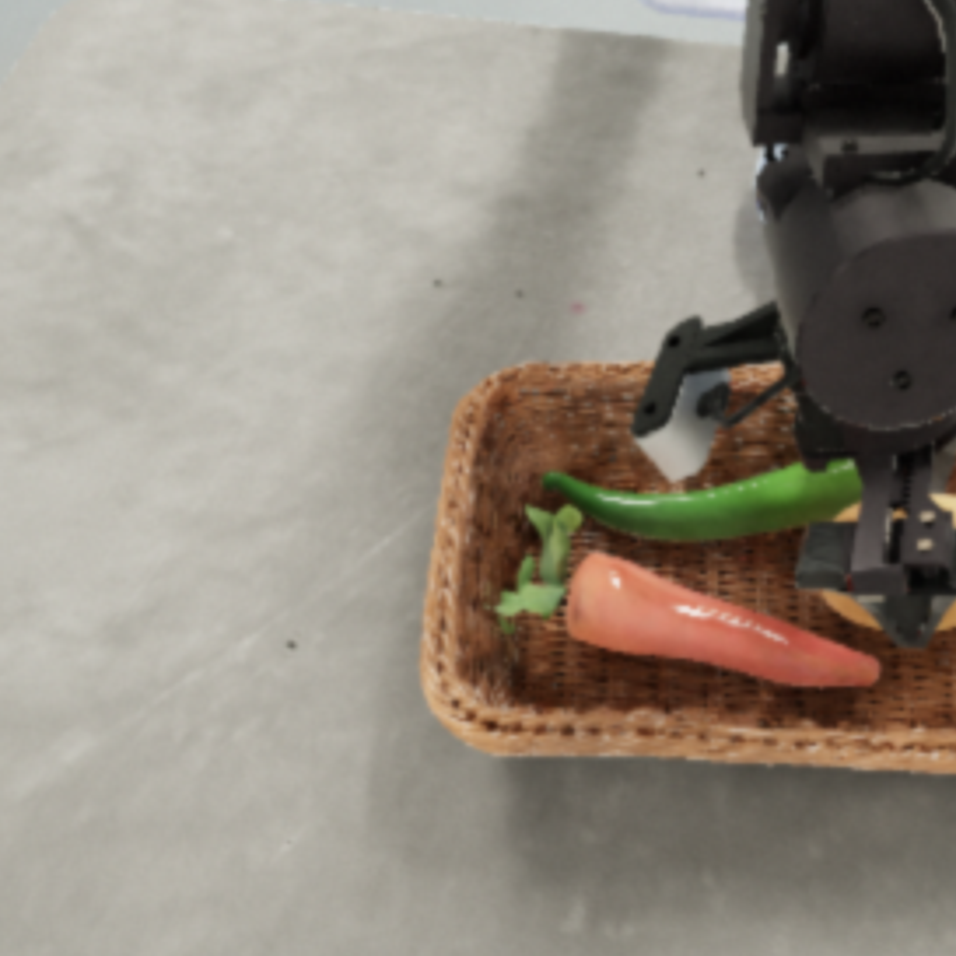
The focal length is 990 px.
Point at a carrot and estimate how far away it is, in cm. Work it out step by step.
Position in the image: (688, 628)
Edge pixels: (571, 589), (861, 686)
Apparent size = √((861 - 571)² + (686 - 589)²) = 306 px
True size ≈ 13.2 cm
Depth = focal length · true size / apparent size = 990 · 13.2 / 306 = 42.7 cm
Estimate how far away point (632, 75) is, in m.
0.67
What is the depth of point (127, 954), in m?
0.43
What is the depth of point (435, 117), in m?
0.66
